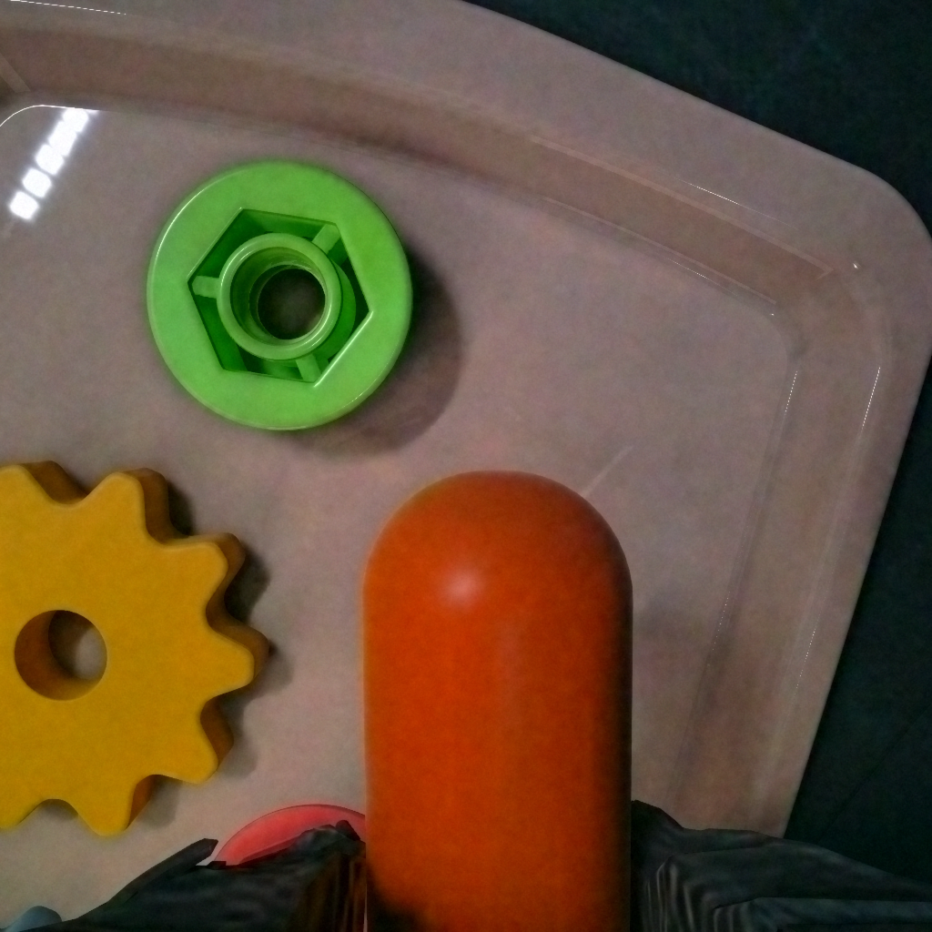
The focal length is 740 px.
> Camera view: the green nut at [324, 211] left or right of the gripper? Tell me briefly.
From what I can see, left.
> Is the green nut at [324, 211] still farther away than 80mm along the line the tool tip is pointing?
No
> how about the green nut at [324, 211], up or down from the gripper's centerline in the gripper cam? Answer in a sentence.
The gripper should go up.
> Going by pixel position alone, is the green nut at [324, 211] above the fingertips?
Yes.
